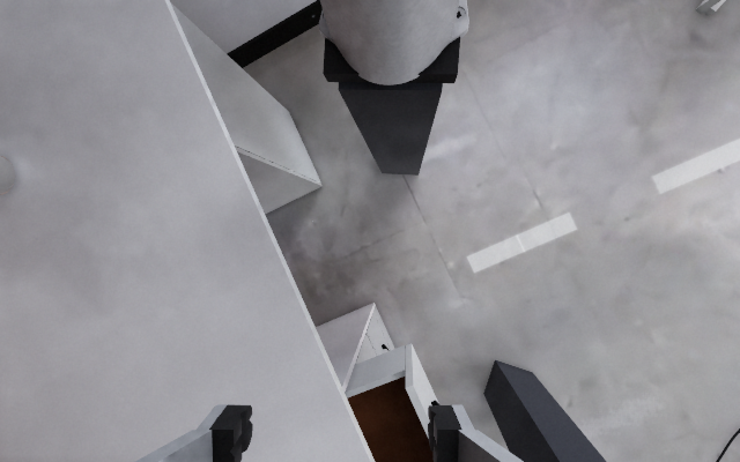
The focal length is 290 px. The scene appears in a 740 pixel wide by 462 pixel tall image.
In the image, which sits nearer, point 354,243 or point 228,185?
point 228,185

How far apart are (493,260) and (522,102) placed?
58.6 cm

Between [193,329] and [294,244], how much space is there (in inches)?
29.46

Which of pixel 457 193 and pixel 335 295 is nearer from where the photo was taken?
pixel 457 193

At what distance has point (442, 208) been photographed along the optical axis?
3.624 ft

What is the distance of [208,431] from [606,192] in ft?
4.29

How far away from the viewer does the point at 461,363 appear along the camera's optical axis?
43.99 inches

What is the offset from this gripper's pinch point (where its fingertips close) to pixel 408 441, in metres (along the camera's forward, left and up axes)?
(0.536, -0.102, -0.400)

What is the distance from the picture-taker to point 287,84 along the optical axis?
116.0 cm

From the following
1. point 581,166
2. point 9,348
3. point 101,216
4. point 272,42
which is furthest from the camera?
point 272,42

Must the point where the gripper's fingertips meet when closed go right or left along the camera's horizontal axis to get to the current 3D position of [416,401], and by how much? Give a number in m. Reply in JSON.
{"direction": "right", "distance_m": 0.094}

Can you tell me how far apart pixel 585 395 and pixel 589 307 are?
32.6 centimetres

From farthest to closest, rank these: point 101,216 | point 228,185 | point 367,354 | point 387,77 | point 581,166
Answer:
point 581,166 → point 367,354 → point 101,216 → point 228,185 → point 387,77

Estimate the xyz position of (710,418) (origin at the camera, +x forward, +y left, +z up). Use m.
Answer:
(1.019, -1.192, -0.658)

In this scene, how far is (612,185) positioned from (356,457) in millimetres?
1174

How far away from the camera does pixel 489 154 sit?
1.08 meters

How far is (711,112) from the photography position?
0.98 metres

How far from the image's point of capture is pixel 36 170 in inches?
18.27

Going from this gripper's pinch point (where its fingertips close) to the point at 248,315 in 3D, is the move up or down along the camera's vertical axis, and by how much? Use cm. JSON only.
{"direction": "down", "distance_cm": 4.1}

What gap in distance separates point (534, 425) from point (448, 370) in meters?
0.39

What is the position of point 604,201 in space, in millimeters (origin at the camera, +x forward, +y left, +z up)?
(1035, -832, 105)

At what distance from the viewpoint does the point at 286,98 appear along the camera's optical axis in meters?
1.16

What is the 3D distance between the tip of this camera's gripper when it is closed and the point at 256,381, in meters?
0.37

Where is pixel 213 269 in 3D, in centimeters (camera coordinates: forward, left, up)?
(43.3, 23.3, -5.8)

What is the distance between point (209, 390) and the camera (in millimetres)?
441

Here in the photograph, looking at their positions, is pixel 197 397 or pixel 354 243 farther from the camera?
pixel 354 243

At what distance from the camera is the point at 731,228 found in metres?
0.99
